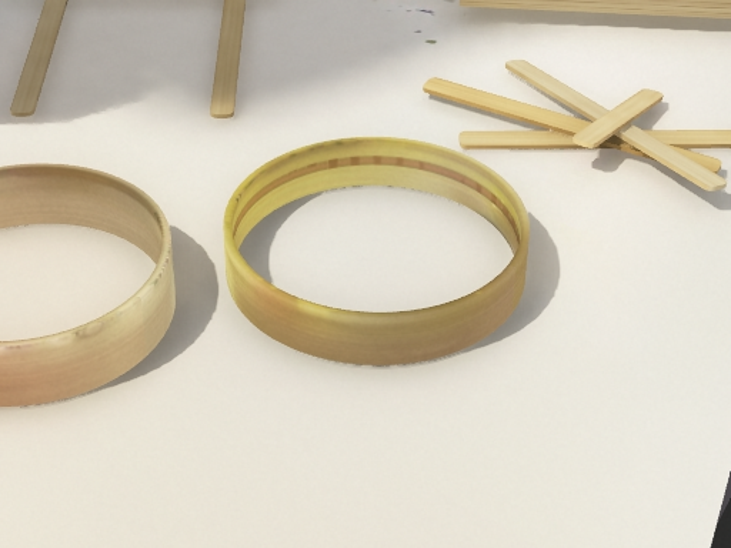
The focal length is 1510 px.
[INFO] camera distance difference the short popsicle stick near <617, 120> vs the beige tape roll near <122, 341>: 10 centimetres
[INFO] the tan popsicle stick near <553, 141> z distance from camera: 53 centimetres
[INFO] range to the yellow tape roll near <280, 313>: 44 centimetres
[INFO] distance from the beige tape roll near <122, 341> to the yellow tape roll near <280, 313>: 5 centimetres
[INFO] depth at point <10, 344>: 41 centimetres
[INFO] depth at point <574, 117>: 54 centimetres
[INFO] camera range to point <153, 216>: 46 centimetres
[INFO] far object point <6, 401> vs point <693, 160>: Point <693, 160>
